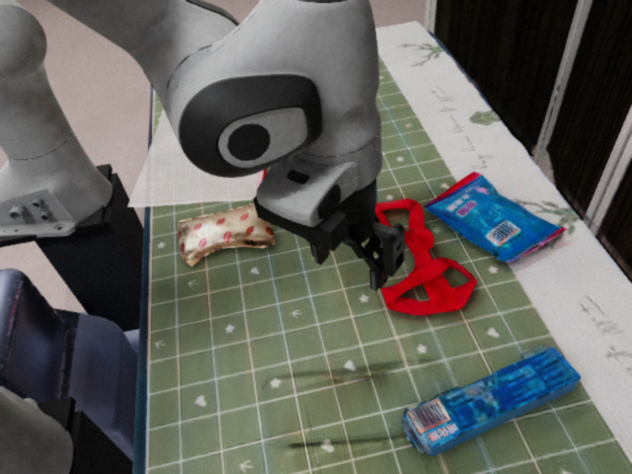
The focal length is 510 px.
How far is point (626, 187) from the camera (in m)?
1.225
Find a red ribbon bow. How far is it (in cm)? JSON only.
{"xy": [454, 297], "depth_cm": 73.1}
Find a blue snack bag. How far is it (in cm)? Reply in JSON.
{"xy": [483, 223], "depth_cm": 79.7}
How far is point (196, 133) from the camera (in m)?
0.372
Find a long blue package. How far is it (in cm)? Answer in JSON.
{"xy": [546, 369], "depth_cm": 61.8}
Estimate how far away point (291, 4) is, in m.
0.357
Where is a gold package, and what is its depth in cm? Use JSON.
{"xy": [209, 235], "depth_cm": 84.6}
